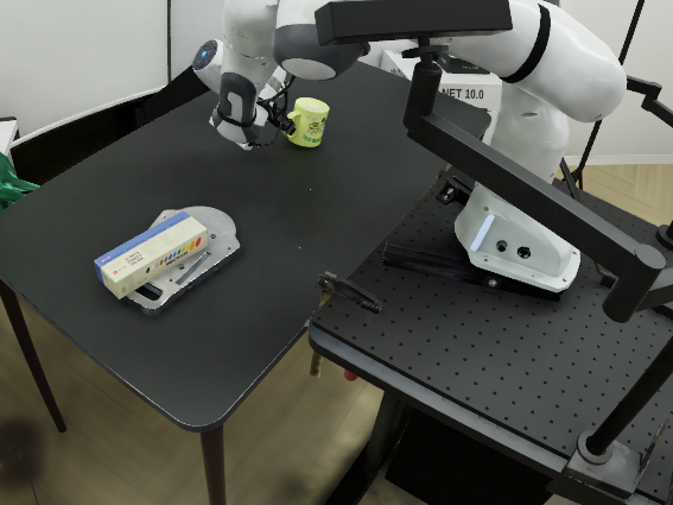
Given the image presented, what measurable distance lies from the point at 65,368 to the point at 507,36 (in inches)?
64.85

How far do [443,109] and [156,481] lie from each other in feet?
4.457

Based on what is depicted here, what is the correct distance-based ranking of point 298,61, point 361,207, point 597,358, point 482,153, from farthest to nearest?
point 361,207
point 597,358
point 298,61
point 482,153

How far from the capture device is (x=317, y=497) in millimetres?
1497

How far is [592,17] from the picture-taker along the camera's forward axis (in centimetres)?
234.4

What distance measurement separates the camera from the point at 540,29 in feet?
2.009

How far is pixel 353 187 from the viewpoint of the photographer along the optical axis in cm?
128.4

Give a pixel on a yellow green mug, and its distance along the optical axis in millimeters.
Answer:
(305,113), 1312 millimeters

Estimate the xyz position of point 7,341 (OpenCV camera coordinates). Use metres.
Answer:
(-1.133, 0.305, 1.720)

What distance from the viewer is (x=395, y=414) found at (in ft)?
4.417

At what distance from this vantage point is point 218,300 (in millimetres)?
993

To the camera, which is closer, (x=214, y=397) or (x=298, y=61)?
(x=298, y=61)

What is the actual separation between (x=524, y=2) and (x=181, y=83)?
152.5cm

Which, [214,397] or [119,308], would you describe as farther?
[119,308]

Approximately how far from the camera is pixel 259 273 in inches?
41.42

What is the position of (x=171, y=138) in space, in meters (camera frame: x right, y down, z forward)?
(-0.410, -0.278, 1.348)

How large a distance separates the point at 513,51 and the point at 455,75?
157.1 centimetres

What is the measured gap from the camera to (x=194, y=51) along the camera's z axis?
2.021m

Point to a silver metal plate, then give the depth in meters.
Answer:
(218, 247), 1.059 meters
